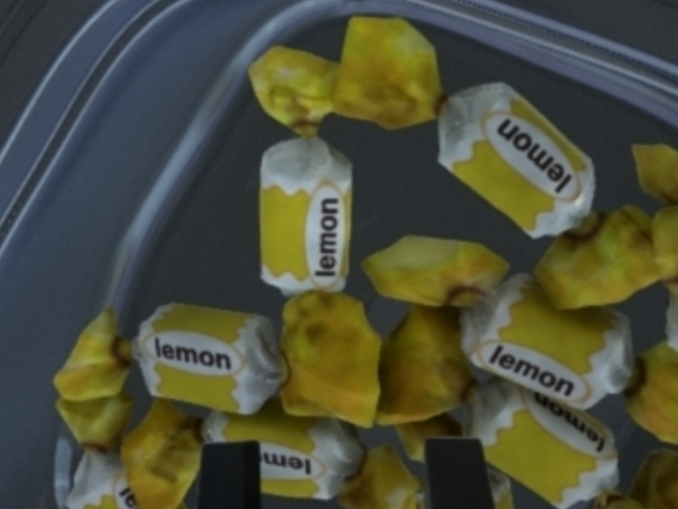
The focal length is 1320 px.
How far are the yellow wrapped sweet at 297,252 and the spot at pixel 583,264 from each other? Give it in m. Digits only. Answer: 0.044
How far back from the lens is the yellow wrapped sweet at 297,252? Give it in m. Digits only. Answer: 0.207
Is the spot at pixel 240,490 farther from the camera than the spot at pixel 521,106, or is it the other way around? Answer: spot at pixel 521,106
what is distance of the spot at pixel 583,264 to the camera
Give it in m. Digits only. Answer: 0.199
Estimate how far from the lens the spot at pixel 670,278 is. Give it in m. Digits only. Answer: 0.200
